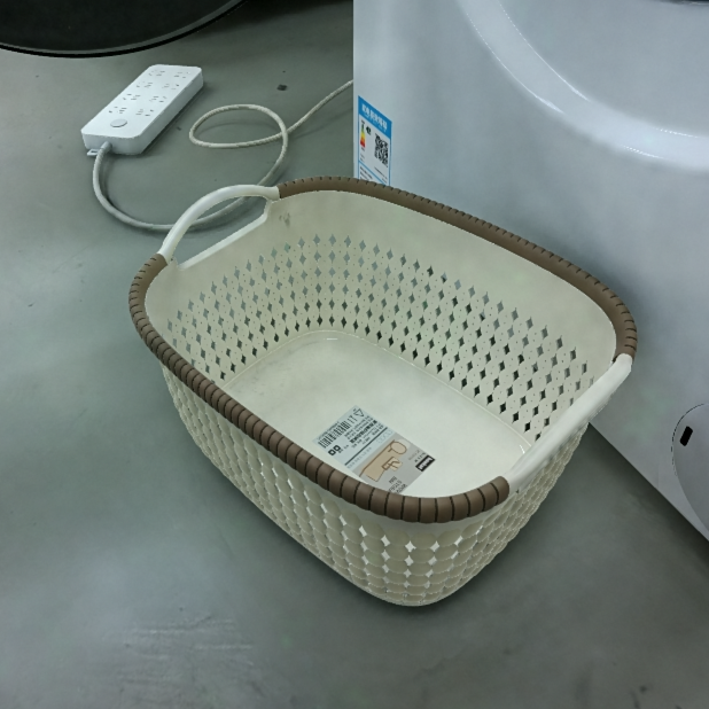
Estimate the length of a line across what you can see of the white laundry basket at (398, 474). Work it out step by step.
Actual size: about 25.2 cm
Edge pixels: (253, 502), (469, 214)
Apparent size = sqrt((469 - 253)^2 + (502 - 214)^2) = 360 px
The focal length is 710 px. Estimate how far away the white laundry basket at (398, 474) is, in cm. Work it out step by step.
Depth = focal length * actual size / apparent size = 710 * 25.2 / 360 = 49.7 cm
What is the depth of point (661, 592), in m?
0.45
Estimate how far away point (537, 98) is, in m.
0.46
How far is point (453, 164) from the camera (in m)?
0.58
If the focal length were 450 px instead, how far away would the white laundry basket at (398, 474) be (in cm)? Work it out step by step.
Depth = focal length * actual size / apparent size = 450 * 25.2 / 360 = 31.5 cm
